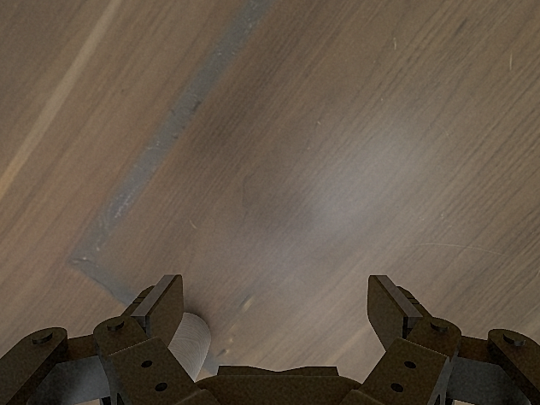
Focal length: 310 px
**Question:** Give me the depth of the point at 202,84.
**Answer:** The depth of the point at 202,84 is 255 mm.

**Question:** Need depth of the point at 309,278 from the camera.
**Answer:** The camera is separated from the point at 309,278 by 280 mm.

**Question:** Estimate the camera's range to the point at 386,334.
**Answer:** The camera is separated from the point at 386,334 by 120 mm.

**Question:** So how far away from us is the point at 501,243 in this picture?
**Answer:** The distance between the lens and the point at 501,243 is 259 mm.

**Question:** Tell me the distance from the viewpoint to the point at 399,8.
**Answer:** The point at 399,8 appears at a camera distance of 231 mm.

